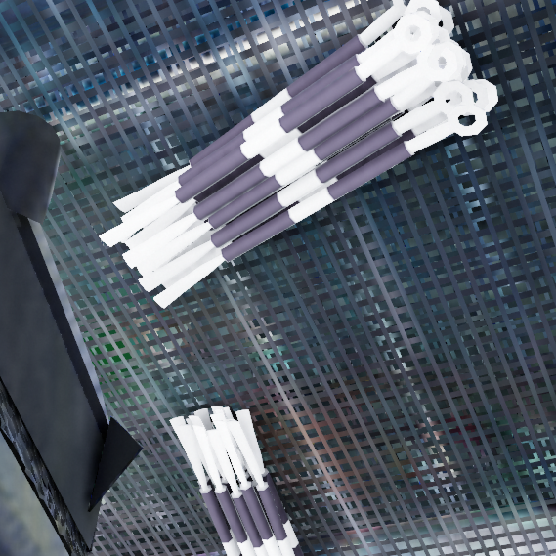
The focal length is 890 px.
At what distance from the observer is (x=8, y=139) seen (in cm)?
9.7

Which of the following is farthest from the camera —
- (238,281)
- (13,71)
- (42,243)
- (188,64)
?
(188,64)

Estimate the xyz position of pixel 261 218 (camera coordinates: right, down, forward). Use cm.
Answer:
(-0.4, -1.5, 22.5)

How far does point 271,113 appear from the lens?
215 mm

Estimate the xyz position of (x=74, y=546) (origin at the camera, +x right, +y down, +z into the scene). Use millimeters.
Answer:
(-27, 36, 120)

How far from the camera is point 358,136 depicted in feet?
0.680

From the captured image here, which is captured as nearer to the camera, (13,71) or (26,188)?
(26,188)

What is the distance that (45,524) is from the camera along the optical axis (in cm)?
10.5

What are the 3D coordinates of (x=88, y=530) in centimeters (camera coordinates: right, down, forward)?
(-2.7, 3.6, 12.8)

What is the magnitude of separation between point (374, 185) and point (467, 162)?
0.025 metres

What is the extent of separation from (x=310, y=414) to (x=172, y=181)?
0.091 metres

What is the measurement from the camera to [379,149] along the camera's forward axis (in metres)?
0.213

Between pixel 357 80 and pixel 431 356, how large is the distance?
9.6 centimetres

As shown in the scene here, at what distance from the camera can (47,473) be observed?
0.378 feet

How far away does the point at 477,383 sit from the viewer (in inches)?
10.41

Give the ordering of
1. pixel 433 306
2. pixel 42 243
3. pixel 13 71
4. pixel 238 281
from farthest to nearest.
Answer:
pixel 433 306 → pixel 238 281 → pixel 13 71 → pixel 42 243

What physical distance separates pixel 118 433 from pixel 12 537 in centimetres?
4.4

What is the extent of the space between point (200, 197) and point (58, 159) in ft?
0.413

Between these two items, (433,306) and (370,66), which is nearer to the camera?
(370,66)

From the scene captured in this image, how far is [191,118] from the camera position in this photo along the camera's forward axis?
0.770ft

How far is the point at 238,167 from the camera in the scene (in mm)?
223

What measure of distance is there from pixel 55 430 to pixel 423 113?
0.396ft

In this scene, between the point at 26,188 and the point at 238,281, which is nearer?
the point at 26,188
